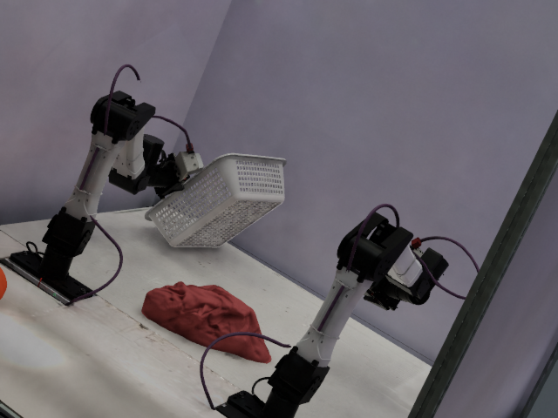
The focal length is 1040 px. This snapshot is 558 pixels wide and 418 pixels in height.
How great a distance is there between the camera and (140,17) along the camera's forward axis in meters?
2.61

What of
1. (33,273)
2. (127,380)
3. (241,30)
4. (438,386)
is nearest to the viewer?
(438,386)

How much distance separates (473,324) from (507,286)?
0.29 meters

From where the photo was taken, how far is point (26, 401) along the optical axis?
5.865 ft

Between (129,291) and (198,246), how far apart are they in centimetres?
45.0

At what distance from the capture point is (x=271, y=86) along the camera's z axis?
2.88m

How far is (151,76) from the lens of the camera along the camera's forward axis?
9.083 ft

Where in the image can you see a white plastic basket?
(195,234)

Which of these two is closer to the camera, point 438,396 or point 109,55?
point 438,396

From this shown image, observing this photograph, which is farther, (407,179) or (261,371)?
(407,179)

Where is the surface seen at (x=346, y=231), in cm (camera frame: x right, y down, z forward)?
(18.3, 6.0, 281.0)

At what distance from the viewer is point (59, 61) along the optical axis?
7.949ft

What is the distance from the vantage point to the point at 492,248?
1460mm

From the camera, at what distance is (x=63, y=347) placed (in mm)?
2013

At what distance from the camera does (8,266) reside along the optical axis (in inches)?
90.45

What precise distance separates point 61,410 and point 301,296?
1087 millimetres

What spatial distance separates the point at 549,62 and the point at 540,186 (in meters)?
1.19

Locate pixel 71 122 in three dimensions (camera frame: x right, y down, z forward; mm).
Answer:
(-515, -215, 2570)
